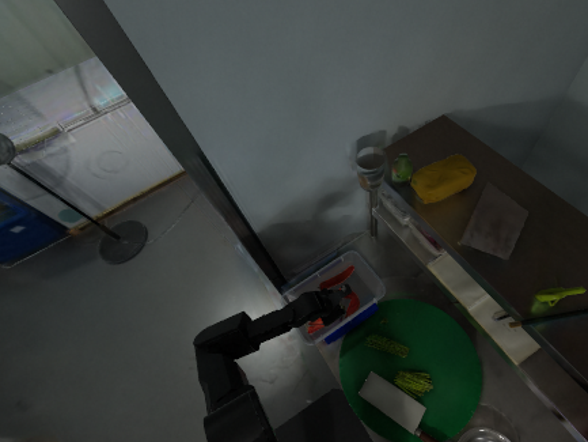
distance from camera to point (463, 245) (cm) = 74.5
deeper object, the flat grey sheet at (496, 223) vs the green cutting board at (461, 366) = green cutting board
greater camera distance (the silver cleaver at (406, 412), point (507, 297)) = silver cleaver at (406, 412)
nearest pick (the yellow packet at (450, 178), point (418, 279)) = yellow packet at (450, 178)
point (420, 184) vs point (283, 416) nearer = point (420, 184)
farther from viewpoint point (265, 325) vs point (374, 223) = point (374, 223)
